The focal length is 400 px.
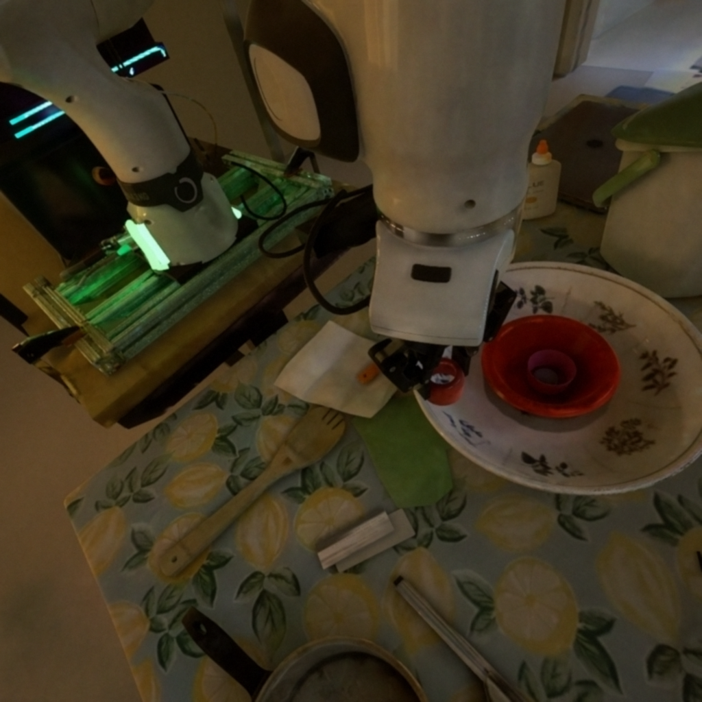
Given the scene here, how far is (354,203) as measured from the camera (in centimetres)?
31.7

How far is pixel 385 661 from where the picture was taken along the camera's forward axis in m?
0.380

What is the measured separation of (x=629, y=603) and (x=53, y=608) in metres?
1.515

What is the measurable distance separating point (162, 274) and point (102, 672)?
1.127 meters

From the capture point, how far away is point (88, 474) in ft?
4.818

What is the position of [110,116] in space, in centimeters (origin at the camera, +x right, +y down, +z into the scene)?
(-29.0, -28.3, 48.3)

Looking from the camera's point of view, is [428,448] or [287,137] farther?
[428,448]

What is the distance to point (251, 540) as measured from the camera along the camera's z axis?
1.563 ft

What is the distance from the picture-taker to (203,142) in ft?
3.490

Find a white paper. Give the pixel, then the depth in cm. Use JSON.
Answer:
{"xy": [320, 362], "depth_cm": 61.3}

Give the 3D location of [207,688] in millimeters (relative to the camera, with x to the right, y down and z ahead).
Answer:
(-143, 335, 397)

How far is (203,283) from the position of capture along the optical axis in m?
0.642

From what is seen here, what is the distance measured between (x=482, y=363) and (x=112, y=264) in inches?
25.68

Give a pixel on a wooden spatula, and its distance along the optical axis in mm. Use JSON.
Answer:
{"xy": [291, 454], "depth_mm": 526}

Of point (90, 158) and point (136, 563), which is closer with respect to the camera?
point (136, 563)

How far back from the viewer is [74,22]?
415mm

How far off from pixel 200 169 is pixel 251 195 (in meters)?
0.252

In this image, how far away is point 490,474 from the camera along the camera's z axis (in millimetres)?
471

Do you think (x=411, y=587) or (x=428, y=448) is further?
(x=428, y=448)
